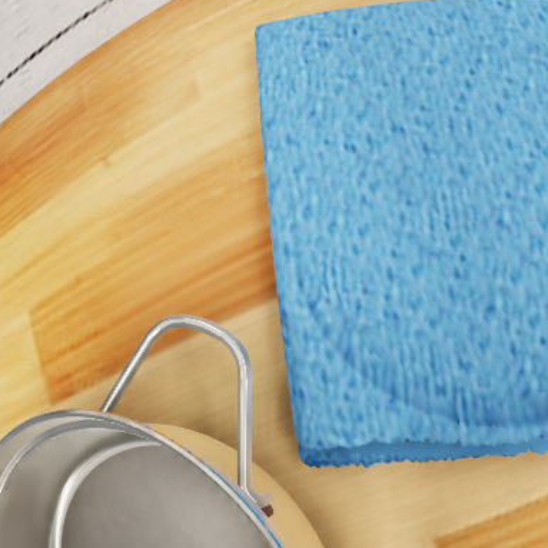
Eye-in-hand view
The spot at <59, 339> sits 14 cm from the camera.
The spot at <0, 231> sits 16 cm from the camera.
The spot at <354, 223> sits 11 cm from the camera.
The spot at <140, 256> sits 13 cm from the camera.
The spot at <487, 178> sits 10 cm from the camera.
